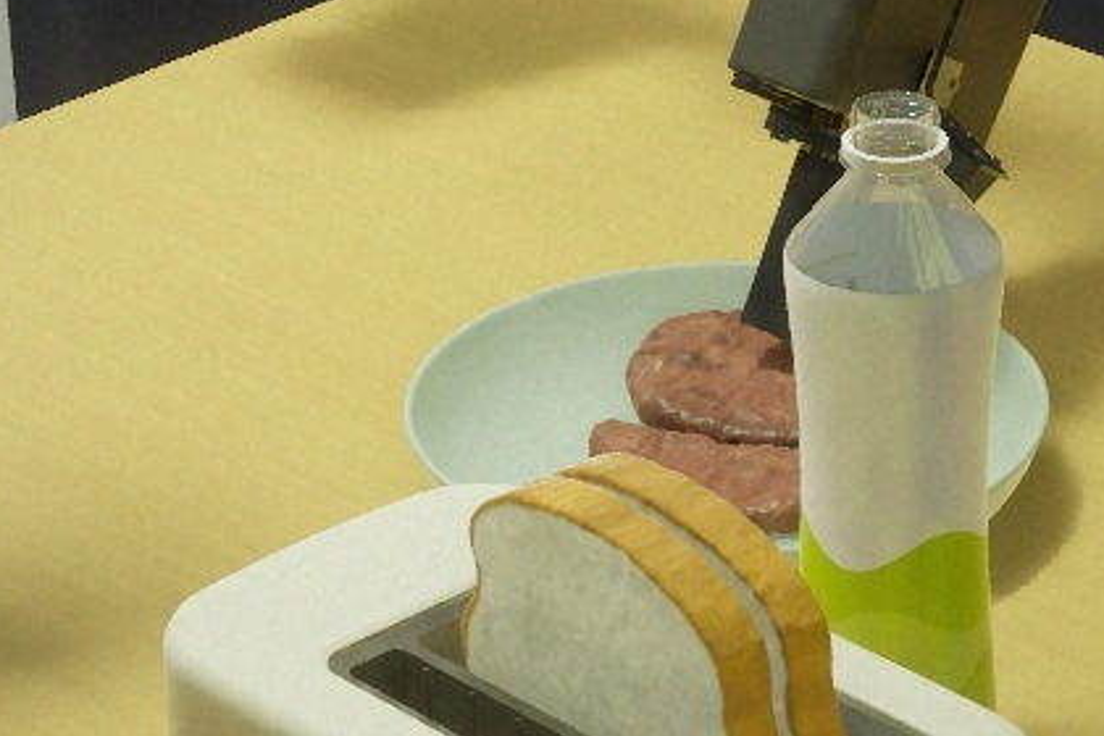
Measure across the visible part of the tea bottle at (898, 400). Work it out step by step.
Physical size: about 5.7 cm
Edge pixels: (796, 398), (990, 403)
Size in pixels = sqrt((990 - 796)^2 + (403 - 398)^2) = 194 px
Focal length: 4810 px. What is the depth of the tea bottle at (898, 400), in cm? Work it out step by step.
Depth = focal length * physical size / size in pixels = 4810 * 5.7 / 194 = 141.3 cm
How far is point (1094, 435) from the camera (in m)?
1.662
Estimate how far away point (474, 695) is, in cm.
119.1
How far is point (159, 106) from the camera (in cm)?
194.4
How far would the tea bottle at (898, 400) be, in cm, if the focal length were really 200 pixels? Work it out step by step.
Depth = focal length * physical size / size in pixels = 200 * 5.7 / 194 = 5.9 cm
